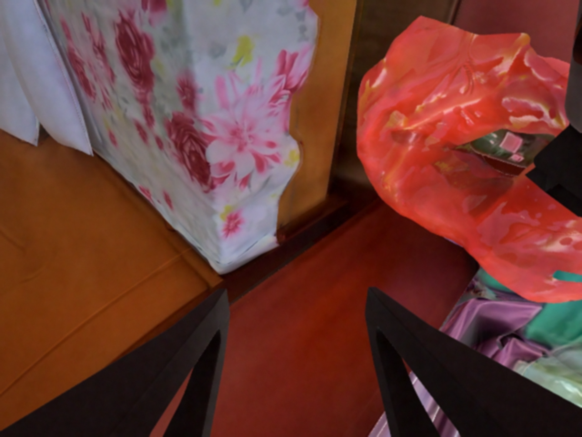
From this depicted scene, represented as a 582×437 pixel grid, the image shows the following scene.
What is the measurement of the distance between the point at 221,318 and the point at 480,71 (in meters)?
0.443

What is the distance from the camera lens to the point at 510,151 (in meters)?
0.512

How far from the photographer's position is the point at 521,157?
1.659 feet

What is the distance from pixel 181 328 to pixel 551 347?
891 millimetres

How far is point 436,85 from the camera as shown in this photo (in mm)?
391

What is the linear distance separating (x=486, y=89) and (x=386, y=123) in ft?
0.419

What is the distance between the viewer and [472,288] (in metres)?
0.750

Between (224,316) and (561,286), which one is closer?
(224,316)

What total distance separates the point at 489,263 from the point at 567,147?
277 mm

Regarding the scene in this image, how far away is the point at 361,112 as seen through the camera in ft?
1.438

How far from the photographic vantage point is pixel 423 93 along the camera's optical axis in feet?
1.298

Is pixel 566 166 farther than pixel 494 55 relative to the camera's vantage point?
No

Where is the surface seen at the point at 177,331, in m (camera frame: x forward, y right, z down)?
(0.075, -0.029, 0.029)

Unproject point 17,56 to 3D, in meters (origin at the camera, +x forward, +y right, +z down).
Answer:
(0.850, -0.784, -0.463)

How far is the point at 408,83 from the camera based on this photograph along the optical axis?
1.268 ft

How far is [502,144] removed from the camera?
1.694 feet

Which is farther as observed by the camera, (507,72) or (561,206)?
(561,206)
